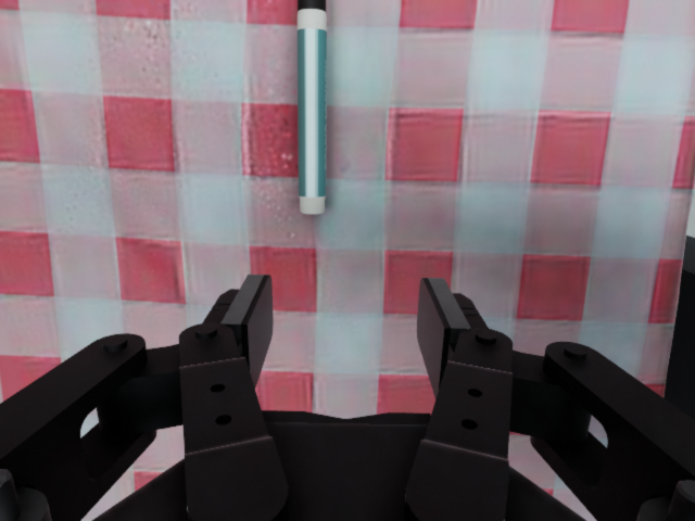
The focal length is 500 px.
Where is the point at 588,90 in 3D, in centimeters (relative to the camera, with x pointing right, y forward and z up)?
(13.4, 27.7, 9.4)

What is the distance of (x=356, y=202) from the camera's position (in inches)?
11.52

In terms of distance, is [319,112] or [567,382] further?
[319,112]

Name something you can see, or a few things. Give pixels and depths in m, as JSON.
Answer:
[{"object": "marker", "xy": [317, 87], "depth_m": 0.264}]

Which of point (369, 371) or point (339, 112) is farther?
point (369, 371)

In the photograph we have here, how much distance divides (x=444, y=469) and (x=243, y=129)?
0.251 m

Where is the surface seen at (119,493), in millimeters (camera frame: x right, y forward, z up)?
(-155, 341, -159)

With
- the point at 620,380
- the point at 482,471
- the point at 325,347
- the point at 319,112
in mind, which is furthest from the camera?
the point at 325,347

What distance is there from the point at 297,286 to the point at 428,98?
5.25 inches

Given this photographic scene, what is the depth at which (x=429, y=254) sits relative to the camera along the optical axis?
0.983 feet

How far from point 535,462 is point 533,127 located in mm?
217

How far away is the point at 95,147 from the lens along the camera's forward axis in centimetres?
28.6

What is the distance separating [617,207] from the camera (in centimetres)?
29.2

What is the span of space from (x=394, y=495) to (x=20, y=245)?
0.309 m

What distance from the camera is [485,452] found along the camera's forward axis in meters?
0.072

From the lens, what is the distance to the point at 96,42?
0.895ft

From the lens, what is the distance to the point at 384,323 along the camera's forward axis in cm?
31.0

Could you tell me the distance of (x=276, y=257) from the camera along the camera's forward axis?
0.301 m
